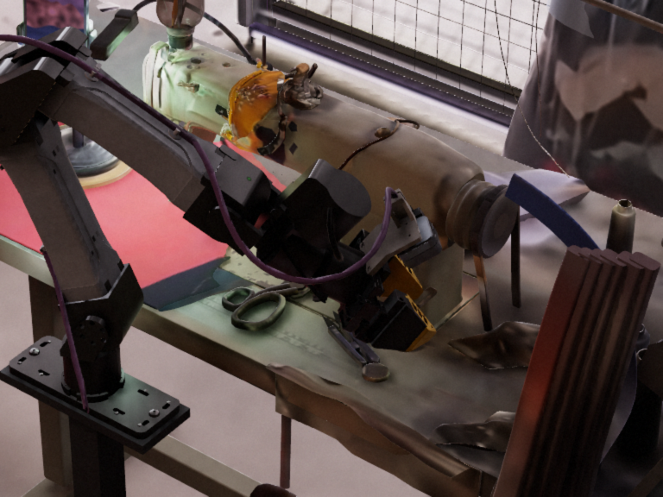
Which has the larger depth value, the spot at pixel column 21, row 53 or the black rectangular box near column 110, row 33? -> The black rectangular box near column 110, row 33
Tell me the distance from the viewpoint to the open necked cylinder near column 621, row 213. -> 2.32 m
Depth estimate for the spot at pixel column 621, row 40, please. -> 3.39 m
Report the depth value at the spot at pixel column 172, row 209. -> 2.49 m
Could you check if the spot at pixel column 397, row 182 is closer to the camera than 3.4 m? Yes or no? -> Yes
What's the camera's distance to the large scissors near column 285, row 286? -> 2.36 m
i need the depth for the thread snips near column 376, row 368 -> 2.24 m
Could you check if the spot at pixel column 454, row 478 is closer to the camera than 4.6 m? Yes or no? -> Yes
